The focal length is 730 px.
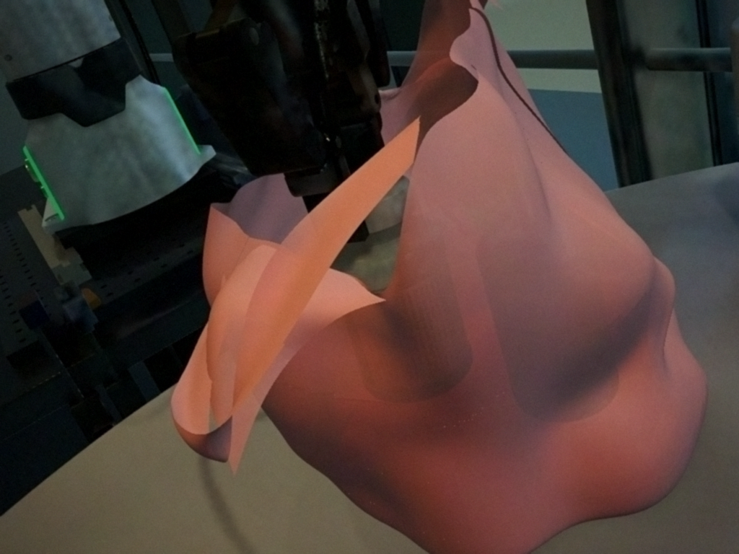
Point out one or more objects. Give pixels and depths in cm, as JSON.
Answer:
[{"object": "crumpled salmon sheet", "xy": [428, 388], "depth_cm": 21.7}]

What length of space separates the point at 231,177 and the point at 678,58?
2.509 ft

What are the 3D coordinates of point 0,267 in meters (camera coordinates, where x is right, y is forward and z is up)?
(-0.399, 0.791, 0.011)

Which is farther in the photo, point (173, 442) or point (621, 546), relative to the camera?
point (173, 442)

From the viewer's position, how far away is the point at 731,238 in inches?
16.41

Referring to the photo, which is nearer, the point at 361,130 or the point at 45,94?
the point at 361,130

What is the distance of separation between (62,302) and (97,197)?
0.603ft

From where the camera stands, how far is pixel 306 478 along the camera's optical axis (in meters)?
0.349

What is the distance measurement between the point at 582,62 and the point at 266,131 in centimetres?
115.2

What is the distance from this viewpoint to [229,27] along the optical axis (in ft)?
0.740

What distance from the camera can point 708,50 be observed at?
107.9cm

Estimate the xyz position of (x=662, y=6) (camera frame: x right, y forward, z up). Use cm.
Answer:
(46.3, 115.7, 42.8)

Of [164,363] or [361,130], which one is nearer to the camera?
[361,130]

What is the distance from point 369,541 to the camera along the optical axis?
30.4 centimetres

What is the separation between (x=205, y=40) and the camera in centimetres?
23.0

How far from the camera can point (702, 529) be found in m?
0.262

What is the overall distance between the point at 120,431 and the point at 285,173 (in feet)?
0.773

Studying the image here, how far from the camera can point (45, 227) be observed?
70.4 centimetres
